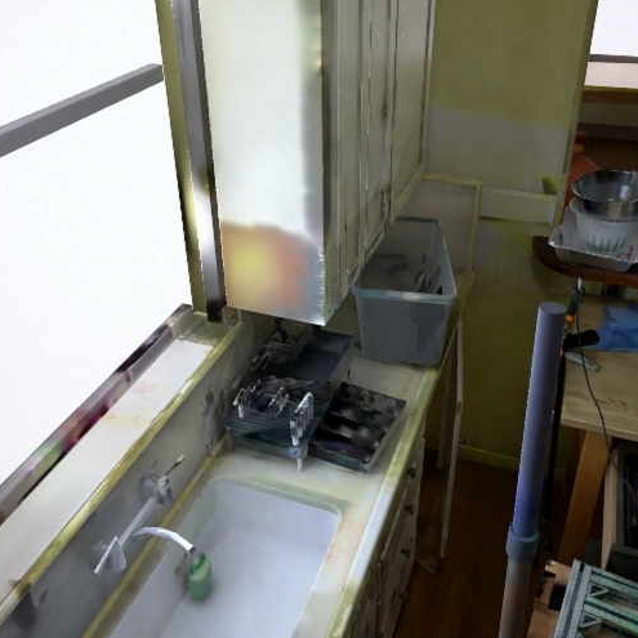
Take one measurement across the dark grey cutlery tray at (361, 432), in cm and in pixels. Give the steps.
Actual size: about 16.2 cm
Edges: (328, 412), (385, 443)
Apparent size = sqrt((385 - 328)^2 + (443 - 412)^2) = 65 px
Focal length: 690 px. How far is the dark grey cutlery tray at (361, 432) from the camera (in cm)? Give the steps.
Distance = focal length * actual size / apparent size = 690 * 16.2 / 65 = 172.0 cm
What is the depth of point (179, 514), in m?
1.54
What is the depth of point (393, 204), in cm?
194.9
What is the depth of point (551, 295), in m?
2.39
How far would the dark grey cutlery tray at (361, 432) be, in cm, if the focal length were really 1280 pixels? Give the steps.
Distance = focal length * actual size / apparent size = 1280 * 16.2 / 65 = 319.0 cm
